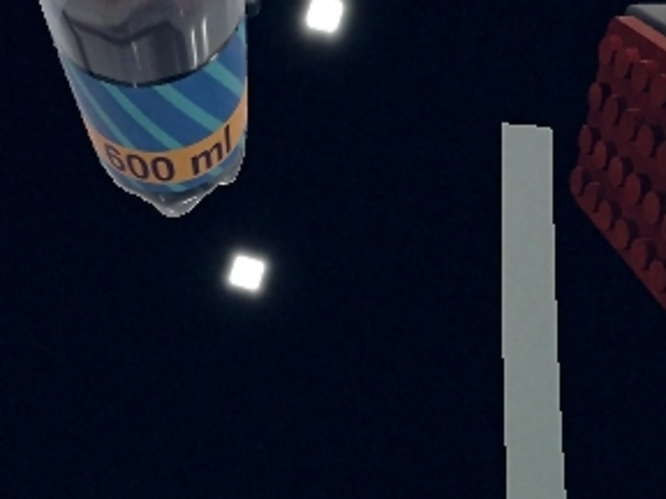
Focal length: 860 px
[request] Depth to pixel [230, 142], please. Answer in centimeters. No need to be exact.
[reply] Depth: 32 centimeters.
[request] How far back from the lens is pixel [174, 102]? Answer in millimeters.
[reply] Close to 266 millimeters.
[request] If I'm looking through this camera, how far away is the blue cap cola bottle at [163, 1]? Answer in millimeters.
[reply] Looks like 221 millimeters.
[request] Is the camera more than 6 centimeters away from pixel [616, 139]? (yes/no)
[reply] yes
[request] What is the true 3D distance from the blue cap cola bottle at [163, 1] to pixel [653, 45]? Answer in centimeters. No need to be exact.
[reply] Somewhere around 16 centimeters.
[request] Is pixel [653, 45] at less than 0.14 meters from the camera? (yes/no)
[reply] yes
